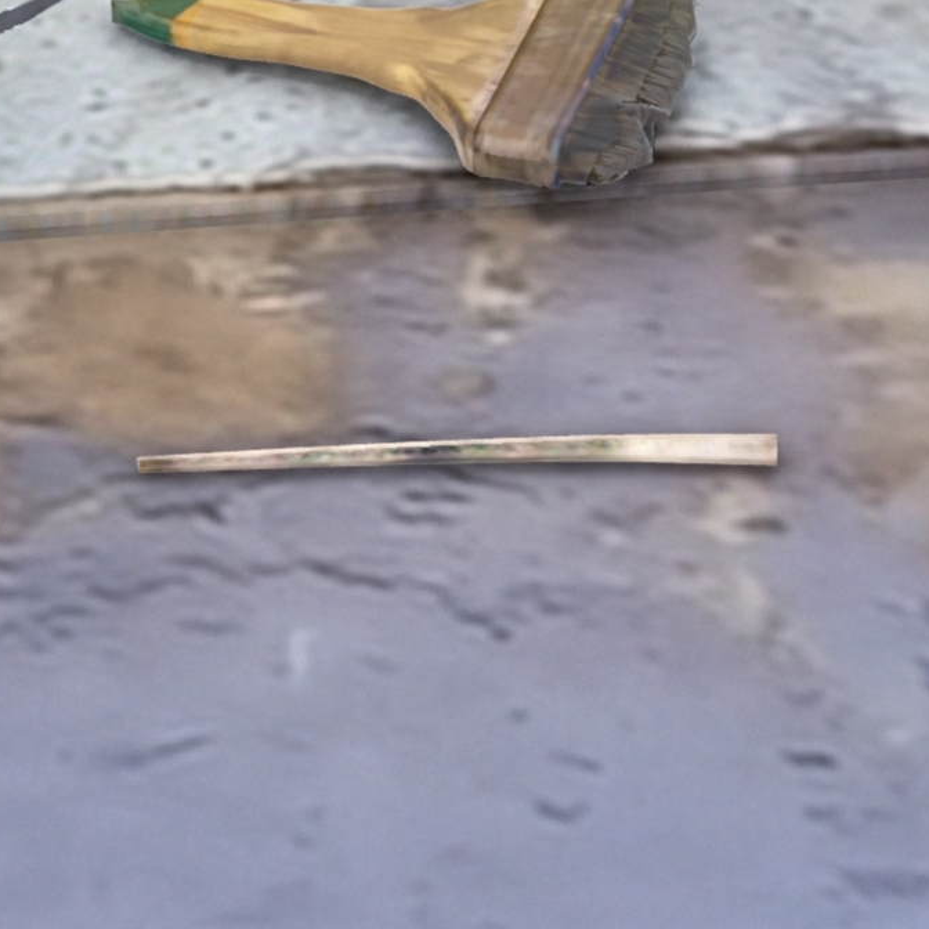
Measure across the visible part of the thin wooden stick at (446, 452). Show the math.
True size ≈ 18.0 cm
Endpoints: (149, 456), (776, 449)
Size in pixels = √((776 - 149)² + (456 - 449)²) = 627 px
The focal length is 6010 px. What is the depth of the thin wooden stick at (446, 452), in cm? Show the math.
Distance from the camera = focal length × true size / size in pixels = 6010 × 18.0 / 627 = 172.5 cm
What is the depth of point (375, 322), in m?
1.786
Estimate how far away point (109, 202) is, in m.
1.827
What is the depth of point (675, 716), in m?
1.633
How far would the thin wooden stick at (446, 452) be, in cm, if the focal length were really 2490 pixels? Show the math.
Distance from the camera = focal length × true size / size in pixels = 2490 × 18.0 / 627 = 71.5 cm
